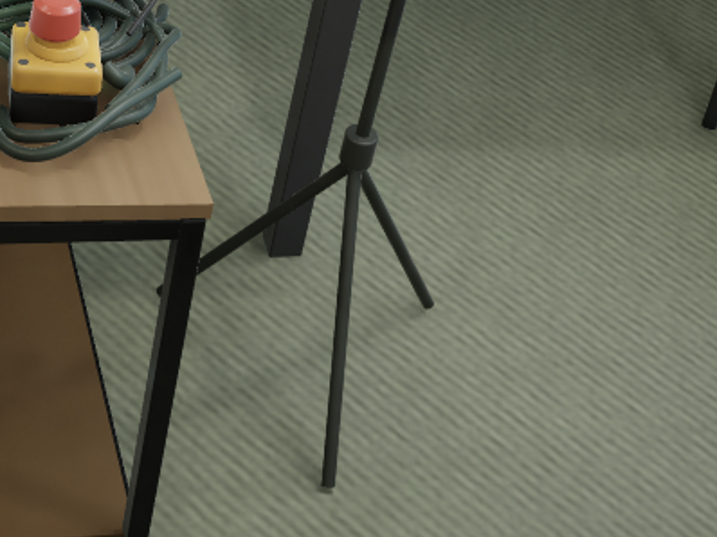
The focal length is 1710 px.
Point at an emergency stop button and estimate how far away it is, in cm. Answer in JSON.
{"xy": [60, 78], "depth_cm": 143.3}
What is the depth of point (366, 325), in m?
2.17
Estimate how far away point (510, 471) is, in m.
2.01
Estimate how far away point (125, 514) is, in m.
1.66
